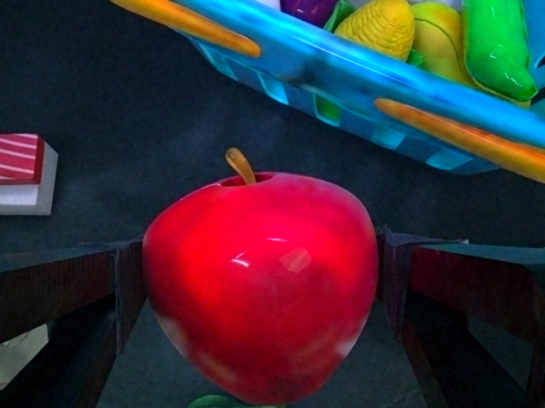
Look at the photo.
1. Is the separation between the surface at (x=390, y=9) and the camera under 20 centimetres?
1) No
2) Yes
1
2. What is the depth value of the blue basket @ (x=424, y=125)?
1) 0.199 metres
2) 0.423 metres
1
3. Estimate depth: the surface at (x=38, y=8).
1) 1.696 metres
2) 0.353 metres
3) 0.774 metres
2
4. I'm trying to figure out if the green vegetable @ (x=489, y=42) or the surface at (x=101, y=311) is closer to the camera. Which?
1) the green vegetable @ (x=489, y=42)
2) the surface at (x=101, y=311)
2
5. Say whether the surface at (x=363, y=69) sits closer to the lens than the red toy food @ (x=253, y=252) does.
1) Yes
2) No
2
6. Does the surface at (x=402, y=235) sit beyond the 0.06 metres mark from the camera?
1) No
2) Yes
2
